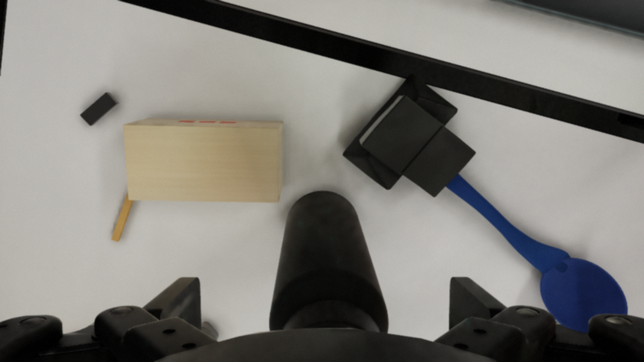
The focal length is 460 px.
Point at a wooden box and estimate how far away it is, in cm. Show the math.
Position in the image: (195, 167)
Edges: (125, 158), (282, 161)
Apparent size = √((282 − 125)² + (161 − 158)²) = 157 px
Real size ≈ 13.5 cm
Distance = focal length × real size ÷ apparent size = 460 × 13.5 ÷ 157 = 39.6 cm
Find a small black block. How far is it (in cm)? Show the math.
Position in the image: (101, 104)
Edges: (85, 121), (113, 96)
Apparent size = √((113 − 85)² + (121 − 96)²) = 38 px
Real size ≈ 3.5 cm
Distance = focal length × real size ÷ apparent size = 460 × 3.5 ÷ 38 = 42.4 cm
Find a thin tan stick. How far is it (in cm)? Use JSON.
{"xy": [124, 215], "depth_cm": 46.1}
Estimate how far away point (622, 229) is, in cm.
48.0
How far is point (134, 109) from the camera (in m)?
0.44
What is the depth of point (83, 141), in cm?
45.0
